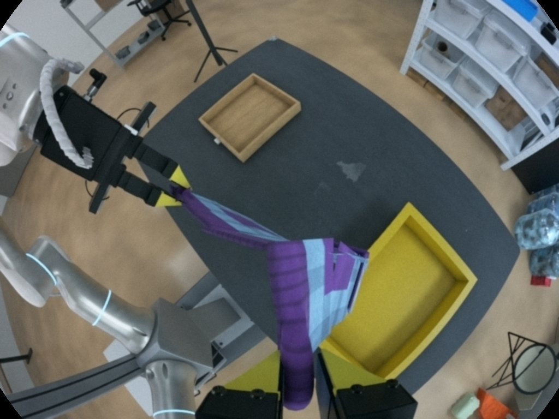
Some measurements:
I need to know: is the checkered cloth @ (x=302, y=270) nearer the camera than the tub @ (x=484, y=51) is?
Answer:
Yes
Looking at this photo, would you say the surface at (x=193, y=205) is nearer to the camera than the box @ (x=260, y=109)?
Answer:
Yes
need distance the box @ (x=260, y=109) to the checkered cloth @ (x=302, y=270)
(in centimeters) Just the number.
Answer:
64
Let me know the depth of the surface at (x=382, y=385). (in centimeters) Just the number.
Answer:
5
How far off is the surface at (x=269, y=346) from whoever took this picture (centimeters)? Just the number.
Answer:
120
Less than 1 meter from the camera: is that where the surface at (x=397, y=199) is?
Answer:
Yes
